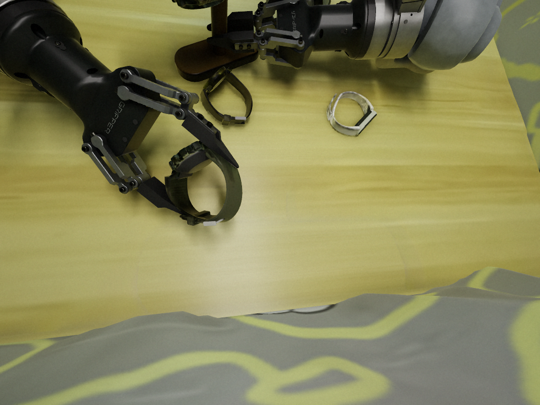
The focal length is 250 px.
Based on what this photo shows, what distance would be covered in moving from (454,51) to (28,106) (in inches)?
19.91

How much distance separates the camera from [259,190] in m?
0.323

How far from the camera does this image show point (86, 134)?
0.740ft

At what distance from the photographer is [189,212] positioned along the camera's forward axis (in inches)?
9.74

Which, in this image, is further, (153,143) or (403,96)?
(403,96)

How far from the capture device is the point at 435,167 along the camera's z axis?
385mm

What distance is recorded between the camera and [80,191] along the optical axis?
282 mm

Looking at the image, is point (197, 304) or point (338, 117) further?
point (338, 117)

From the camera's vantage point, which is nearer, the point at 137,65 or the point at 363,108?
the point at 137,65

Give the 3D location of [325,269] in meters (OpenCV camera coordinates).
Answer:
(0.069, 0.084, 0.315)

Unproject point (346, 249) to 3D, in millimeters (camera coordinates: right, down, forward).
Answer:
(99, 61, 326)

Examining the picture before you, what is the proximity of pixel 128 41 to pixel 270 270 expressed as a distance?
356mm

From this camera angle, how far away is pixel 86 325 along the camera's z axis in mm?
254

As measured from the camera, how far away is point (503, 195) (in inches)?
15.64

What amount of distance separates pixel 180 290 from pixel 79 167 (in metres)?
0.183

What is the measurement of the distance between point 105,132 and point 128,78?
55mm

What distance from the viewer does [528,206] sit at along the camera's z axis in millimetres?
402
